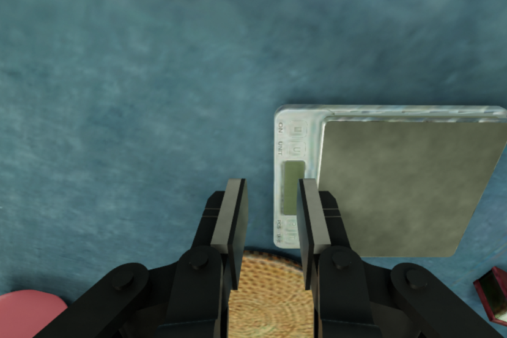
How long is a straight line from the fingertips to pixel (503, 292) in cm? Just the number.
21.6
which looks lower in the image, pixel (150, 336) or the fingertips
pixel (150, 336)
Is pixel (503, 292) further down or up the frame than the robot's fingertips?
down
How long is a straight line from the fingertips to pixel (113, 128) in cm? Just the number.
11.2
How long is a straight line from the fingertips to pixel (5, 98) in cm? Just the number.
16.1
